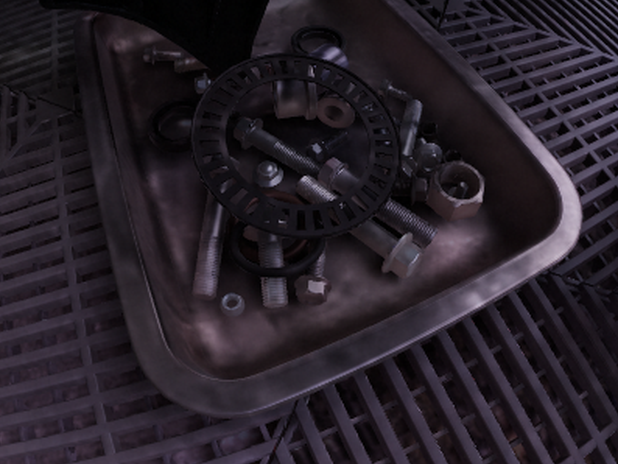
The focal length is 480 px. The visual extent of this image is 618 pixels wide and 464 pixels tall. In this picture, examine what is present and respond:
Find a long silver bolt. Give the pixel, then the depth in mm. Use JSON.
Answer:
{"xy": [209, 290], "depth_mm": 188}

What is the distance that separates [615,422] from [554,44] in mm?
261

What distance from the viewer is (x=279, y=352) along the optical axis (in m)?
0.184

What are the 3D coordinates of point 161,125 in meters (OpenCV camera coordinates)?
(-0.079, -0.055, 0.241)

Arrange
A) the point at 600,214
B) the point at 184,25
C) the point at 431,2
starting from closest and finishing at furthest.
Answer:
the point at 184,25 → the point at 600,214 → the point at 431,2

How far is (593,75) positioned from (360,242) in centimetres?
22.1

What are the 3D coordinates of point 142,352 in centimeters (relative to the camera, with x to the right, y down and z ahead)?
(-5.5, 4.2, 15.1)

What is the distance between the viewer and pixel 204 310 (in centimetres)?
19.3

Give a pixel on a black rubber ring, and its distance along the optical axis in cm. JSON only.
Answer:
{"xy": [279, 271], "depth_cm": 18.3}

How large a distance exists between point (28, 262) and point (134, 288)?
3.37 inches

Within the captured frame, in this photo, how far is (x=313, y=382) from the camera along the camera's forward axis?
149 mm

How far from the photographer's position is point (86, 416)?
0.186m

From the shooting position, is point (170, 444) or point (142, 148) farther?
point (142, 148)

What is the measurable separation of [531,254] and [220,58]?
0.564ft

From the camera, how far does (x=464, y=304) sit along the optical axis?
163 mm

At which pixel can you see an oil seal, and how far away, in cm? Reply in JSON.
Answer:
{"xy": [156, 136], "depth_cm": 23.0}

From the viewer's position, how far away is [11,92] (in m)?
0.266

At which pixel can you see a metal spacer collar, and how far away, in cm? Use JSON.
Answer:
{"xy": [293, 98], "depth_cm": 22.4}

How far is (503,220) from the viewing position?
0.710 feet

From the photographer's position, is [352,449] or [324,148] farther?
[324,148]

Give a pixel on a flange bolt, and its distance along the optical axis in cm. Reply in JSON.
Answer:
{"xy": [287, 153], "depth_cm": 22.2}

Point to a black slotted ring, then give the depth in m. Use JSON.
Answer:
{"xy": [270, 59], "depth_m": 0.217}

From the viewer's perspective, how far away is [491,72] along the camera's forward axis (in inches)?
10.86
